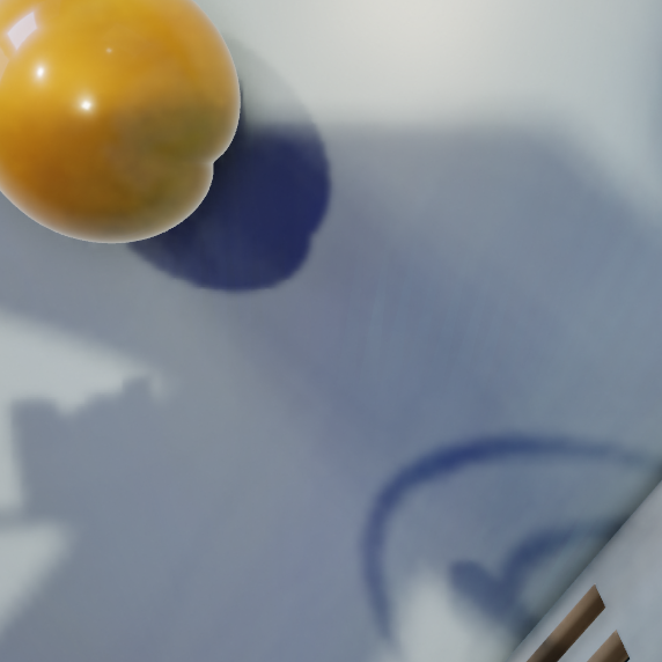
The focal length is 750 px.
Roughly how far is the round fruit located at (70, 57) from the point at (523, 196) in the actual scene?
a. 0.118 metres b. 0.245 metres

a.

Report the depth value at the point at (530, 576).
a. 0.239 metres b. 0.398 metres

a.

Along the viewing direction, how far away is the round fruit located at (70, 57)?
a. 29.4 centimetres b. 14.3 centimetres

b.

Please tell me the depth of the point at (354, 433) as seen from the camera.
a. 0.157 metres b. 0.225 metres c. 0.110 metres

b.

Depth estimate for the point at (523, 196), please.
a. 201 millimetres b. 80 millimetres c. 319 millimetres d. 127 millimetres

a.

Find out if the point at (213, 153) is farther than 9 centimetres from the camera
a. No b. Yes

b.

